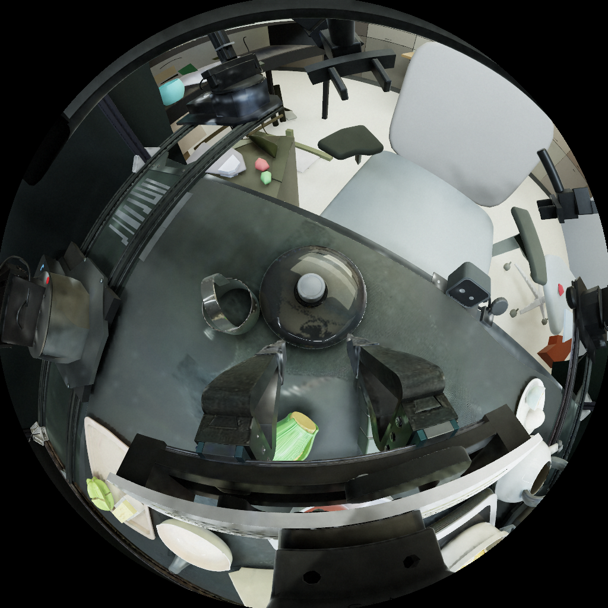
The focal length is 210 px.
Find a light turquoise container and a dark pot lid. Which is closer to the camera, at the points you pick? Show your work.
Light turquoise container: pixel (175, 100), depth ~ 39.1 cm
Dark pot lid: pixel (304, 303), depth ~ 20.8 cm
Compare the depths: 20.8 < 39.1
Closer: dark pot lid
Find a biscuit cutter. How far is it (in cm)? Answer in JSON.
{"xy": [217, 314], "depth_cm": 15.9}
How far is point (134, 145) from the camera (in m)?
0.231
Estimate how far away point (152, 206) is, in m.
0.271
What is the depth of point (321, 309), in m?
0.208
